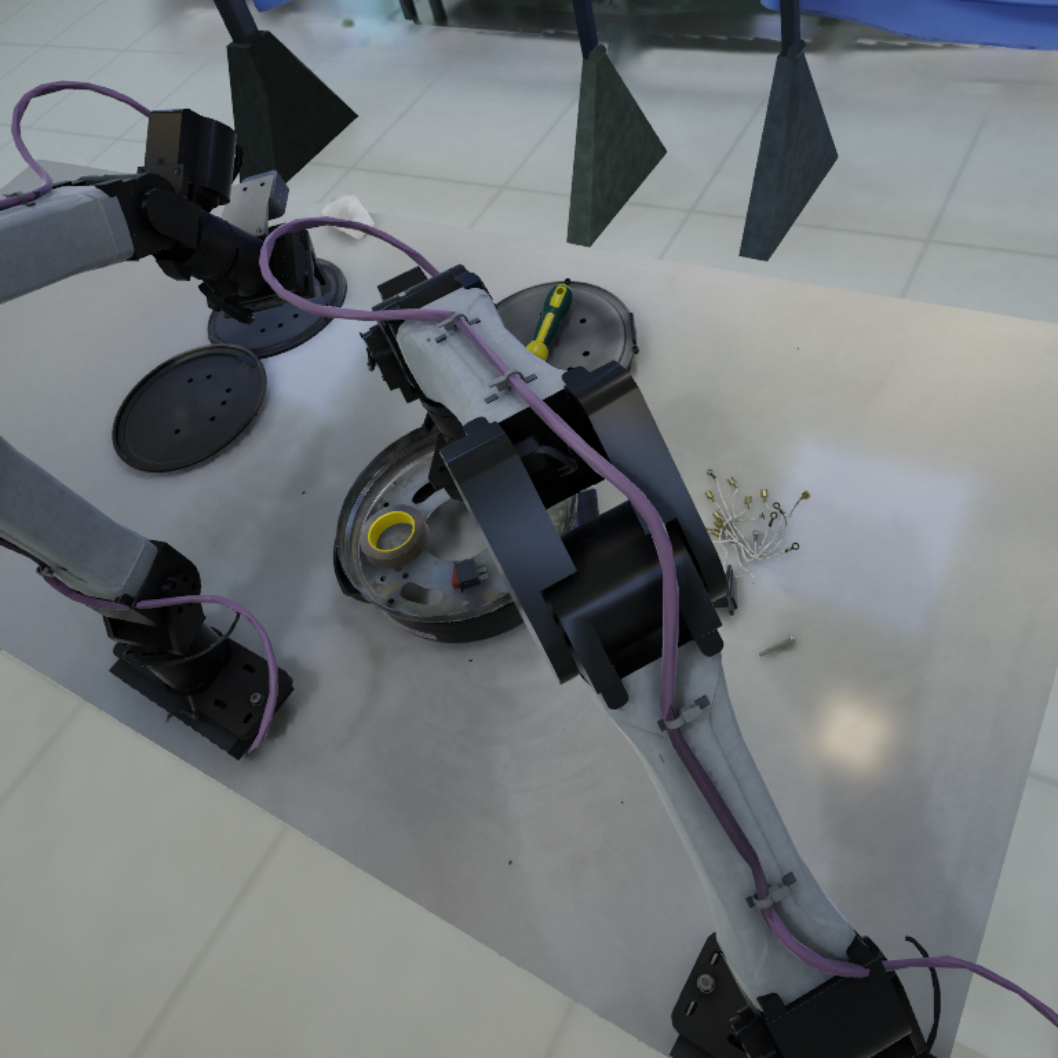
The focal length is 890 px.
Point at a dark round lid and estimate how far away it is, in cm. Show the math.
Position in the image: (167, 402)
Endpoints: (115, 452), (262, 363)
Apparent size = √((262 − 115)² + (452 − 363)²) = 172 px
Physical size ≈ 21.3 cm
Distance from the camera = focal length × physical size / apparent size = 890 × 21.3 / 172 = 110.2 cm
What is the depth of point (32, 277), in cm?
61.6
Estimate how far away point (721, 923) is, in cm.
46.2
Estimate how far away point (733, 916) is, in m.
0.44
